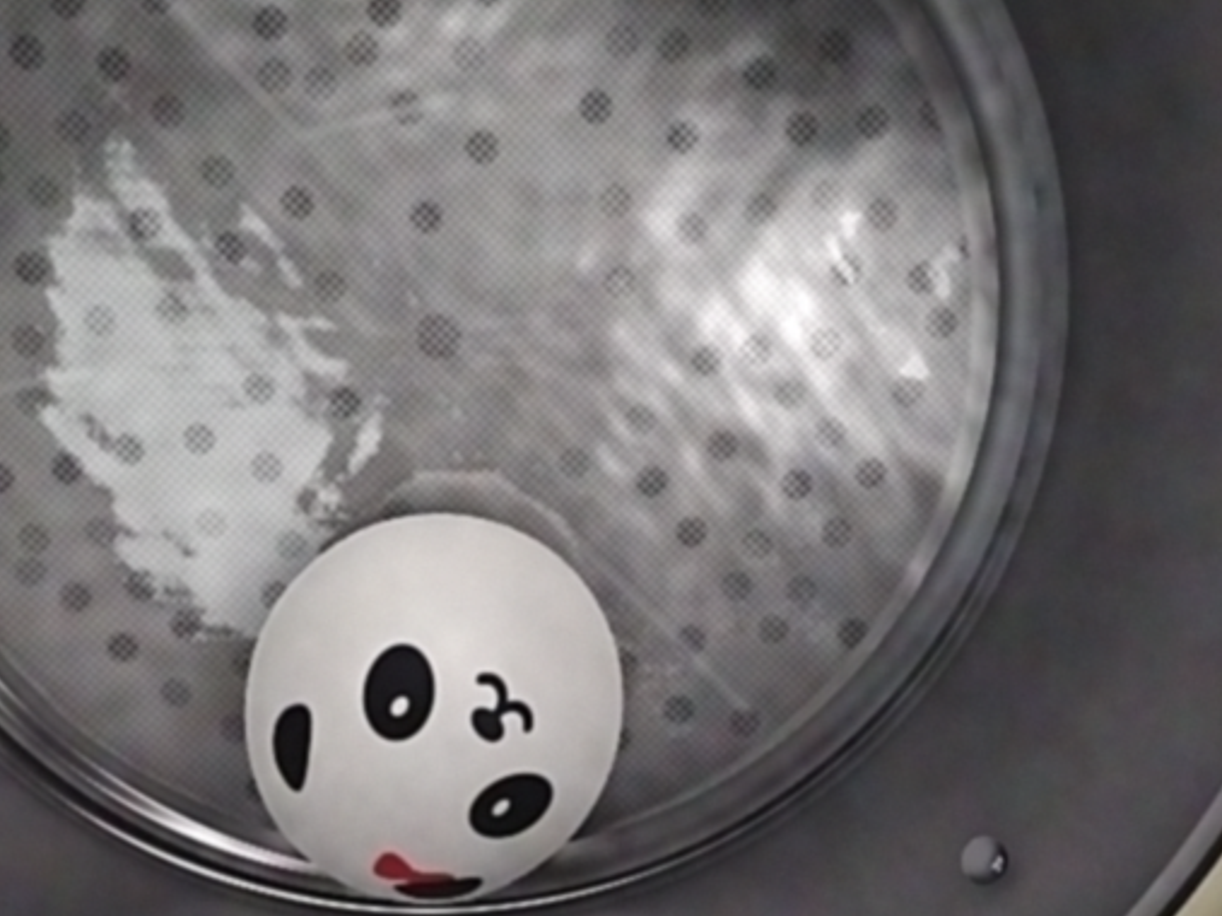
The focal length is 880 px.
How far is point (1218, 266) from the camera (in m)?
0.126
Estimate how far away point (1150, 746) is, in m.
0.123
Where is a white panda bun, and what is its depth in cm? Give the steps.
Location: (444, 772)
Edges: (433, 513), (433, 903)
Apparent span = 903 − 513 = 390 px
Physical span ≈ 6.4 cm
Depth = focal length × physical span ÷ apparent span = 880 × 6.4 ÷ 390 = 14.4 cm
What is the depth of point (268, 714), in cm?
14.5
